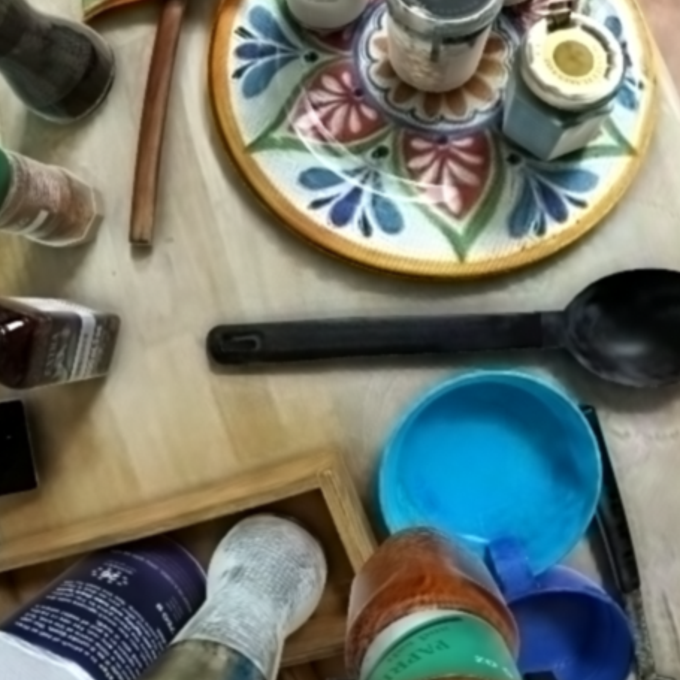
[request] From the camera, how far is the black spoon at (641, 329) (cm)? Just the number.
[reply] 31.0
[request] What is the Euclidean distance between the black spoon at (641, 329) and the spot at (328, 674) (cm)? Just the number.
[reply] 28.4
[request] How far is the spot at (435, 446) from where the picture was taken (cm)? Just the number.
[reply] 32.3
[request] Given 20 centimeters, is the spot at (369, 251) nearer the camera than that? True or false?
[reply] false
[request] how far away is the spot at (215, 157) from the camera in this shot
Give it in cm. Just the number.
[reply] 33.2
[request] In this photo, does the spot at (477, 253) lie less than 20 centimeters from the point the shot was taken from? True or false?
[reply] false
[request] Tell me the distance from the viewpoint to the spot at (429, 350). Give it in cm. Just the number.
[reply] 31.2
